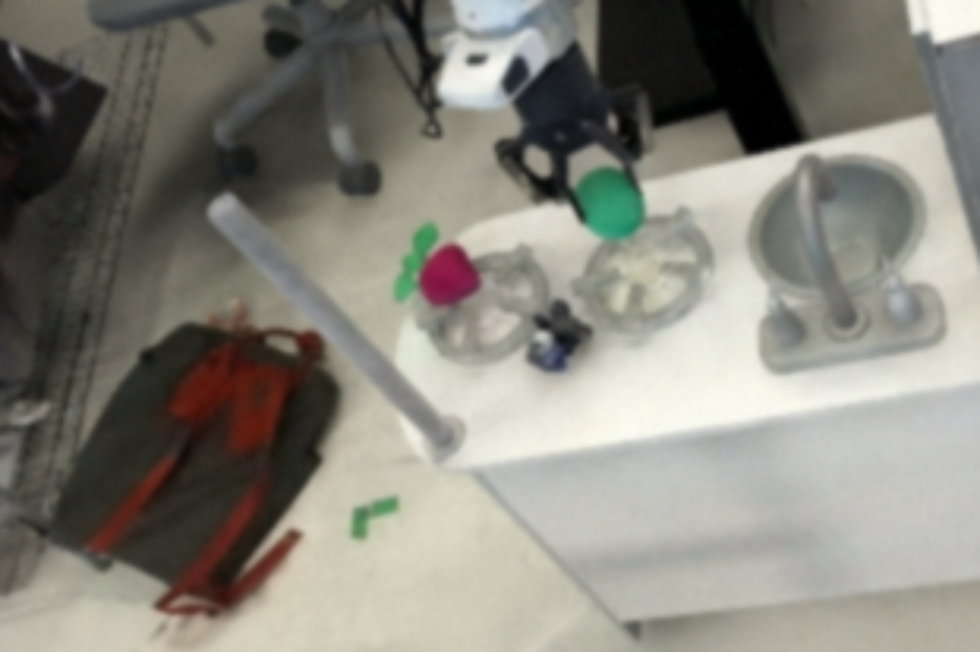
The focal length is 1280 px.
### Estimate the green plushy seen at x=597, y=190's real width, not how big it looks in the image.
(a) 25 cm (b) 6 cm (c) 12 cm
(b)

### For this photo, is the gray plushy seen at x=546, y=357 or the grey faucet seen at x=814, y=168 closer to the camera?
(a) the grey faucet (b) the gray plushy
(a)

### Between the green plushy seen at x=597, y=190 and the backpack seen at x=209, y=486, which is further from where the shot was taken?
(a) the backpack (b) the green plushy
(a)

